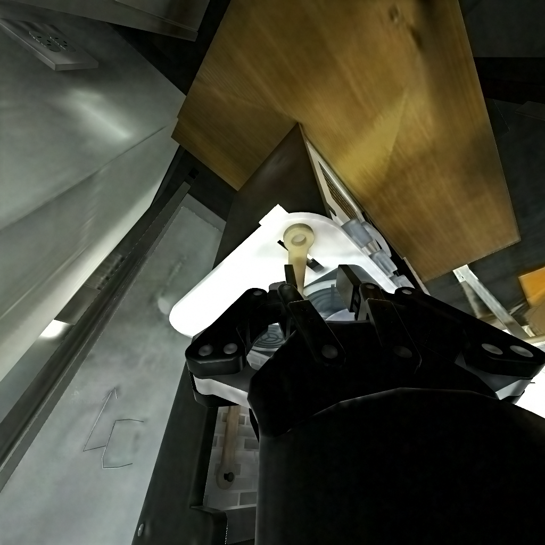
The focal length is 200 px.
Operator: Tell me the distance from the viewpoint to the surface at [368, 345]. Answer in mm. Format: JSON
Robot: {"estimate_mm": 84}
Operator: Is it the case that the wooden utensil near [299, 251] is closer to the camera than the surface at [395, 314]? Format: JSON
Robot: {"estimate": false}
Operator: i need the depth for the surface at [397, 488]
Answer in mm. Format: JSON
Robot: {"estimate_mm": 28}
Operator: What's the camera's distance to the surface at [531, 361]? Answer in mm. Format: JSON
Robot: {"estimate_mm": 73}
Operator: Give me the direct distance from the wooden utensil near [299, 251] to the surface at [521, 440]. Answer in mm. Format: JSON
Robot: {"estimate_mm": 169}
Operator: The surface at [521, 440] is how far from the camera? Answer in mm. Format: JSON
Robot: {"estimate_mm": 31}
